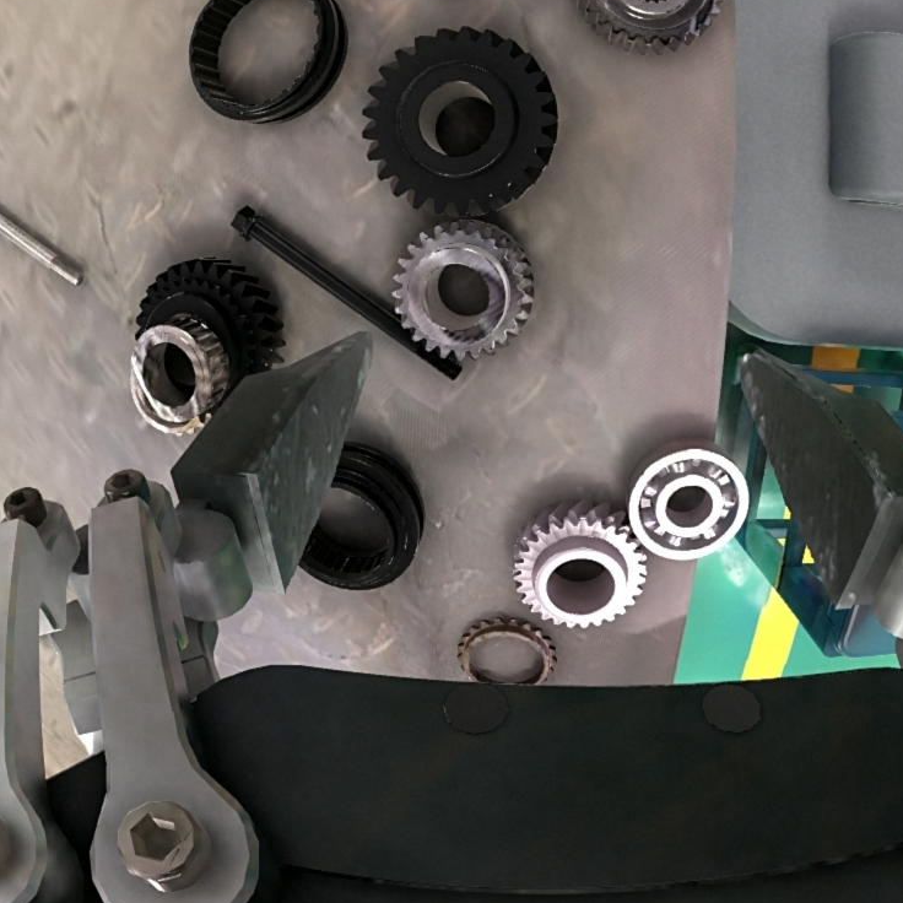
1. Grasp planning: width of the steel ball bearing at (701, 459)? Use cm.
5.1 cm
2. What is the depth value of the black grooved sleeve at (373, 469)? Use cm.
25.6 cm
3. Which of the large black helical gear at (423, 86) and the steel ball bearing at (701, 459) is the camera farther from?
the steel ball bearing
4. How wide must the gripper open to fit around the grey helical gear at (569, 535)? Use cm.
5.8 cm
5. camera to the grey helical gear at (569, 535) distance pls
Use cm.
26.0 cm
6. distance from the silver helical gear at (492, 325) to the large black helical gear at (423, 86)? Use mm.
89 mm
